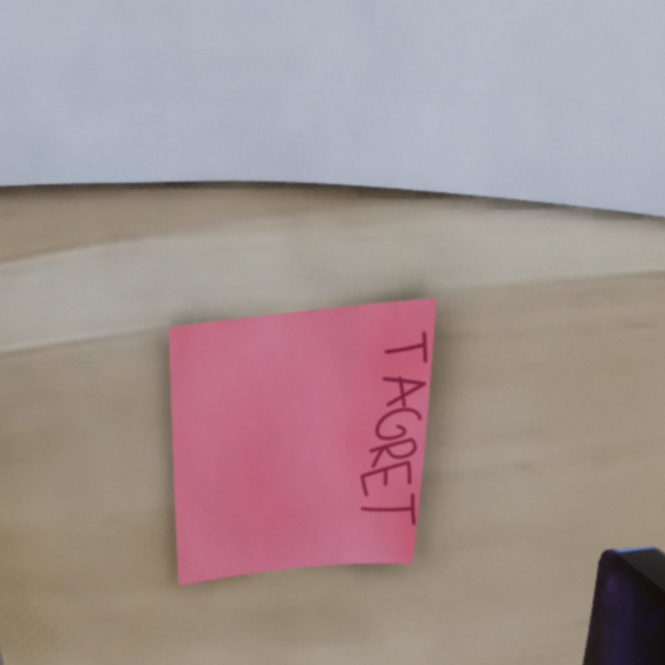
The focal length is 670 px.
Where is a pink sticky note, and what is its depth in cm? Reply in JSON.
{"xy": [341, 449], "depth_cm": 19.1}
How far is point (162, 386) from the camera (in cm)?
19.1
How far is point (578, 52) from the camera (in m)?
0.172
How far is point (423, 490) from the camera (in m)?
0.195
